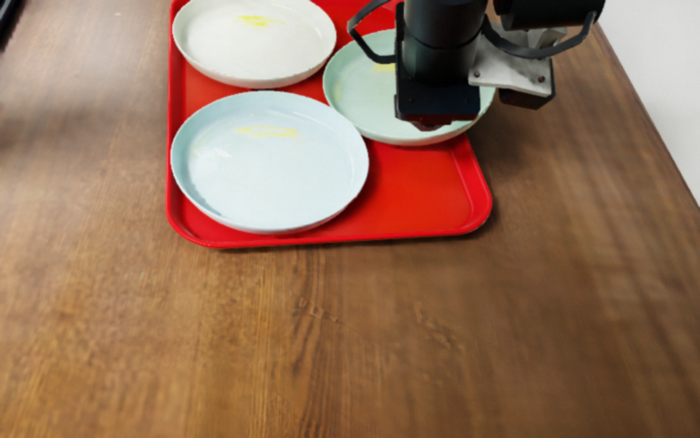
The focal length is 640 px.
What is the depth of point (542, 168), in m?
0.67
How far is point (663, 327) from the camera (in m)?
0.56
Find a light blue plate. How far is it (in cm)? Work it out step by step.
Position in the image: (231, 160)
Opposite edges: (170, 163), (369, 163)
Size in pixels = 369 - 170 = 199 px
Actual size ≈ 18.6 cm
Distance from the camera = focal length × actual size / size in pixels = 640 × 18.6 / 199 = 59.8 cm
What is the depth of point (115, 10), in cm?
76.9
